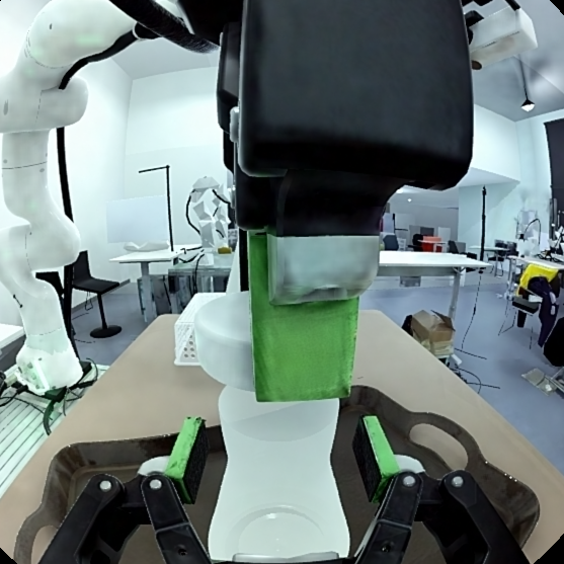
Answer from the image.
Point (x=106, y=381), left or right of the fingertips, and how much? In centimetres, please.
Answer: left 27.7 centimetres
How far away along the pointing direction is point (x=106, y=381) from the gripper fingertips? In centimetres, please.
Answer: 20.7 centimetres
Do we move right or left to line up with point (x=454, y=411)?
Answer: right
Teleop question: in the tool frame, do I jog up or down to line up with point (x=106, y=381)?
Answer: down
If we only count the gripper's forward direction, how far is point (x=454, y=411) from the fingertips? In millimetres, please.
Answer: 127 millimetres
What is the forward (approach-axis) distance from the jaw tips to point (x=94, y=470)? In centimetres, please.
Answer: 3.3 centimetres
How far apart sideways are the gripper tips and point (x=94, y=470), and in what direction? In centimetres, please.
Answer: left 19.1 centimetres
